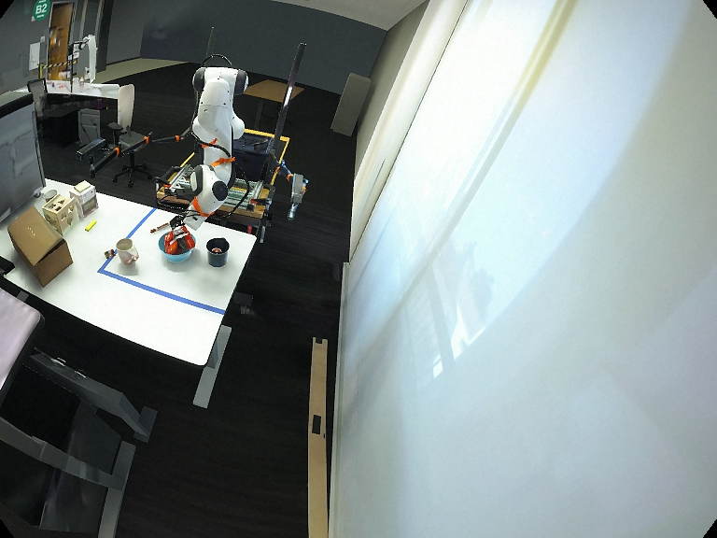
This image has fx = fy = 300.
Question: Can you estimate how far the cardboard box at pixel 37,234 is from the wooden shape sorter box at pixel 71,219? Use a full sentence.
Answer: The segment joining the wooden shape sorter box at pixel 71,219 and the cardboard box at pixel 37,234 has a length of 10.3 in.

Question: How far away from the viewer does the beige mug at pixel 121,247 sit? Use a full sentence.
Answer: Along the camera's viewing axis, the beige mug at pixel 121,247 is 39.9 in out.

Question: How far from the camera would you say the wooden shape sorter box at pixel 71,219 is? Use a full sentence.
Answer: The range from the camera to the wooden shape sorter box at pixel 71,219 is 39.3 in.

Question: I want to know how far point 195,266 is from the camera. Tell me briefly.
Answer: From the lens, point 195,266 is about 46.7 in away.

Question: Please tell me the depth of the cardboard box at pixel 37,234 as seen from the camera. Use a full sentence.
Answer: Seen from the camera, the cardboard box at pixel 37,234 lies at a depth of 30.0 in.

Question: Is point 91,303 more remote from the camera than the dark cup at pixel 211,244? True or false?
Answer: False

Question: Point 180,281 — depth? Tell me briefly.
Answer: The z-distance from the camera to point 180,281 is 43.3 in.

